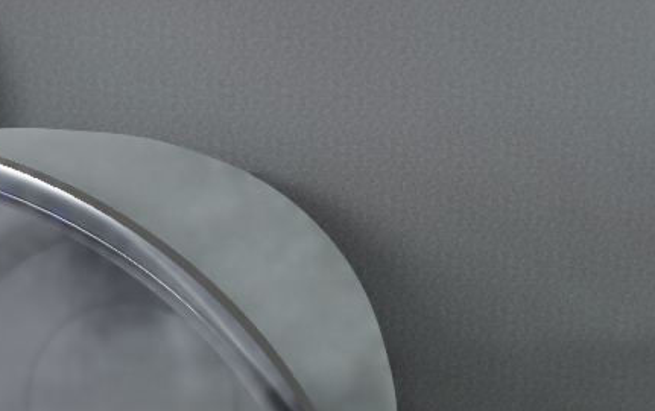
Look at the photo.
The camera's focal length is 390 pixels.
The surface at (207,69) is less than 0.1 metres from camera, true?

no

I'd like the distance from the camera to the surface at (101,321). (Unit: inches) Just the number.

8.2

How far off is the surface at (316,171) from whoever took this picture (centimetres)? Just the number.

22.0

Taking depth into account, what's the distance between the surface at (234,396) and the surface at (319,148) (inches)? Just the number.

5.1

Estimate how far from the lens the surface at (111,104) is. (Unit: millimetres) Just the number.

236

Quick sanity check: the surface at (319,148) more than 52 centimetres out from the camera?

no

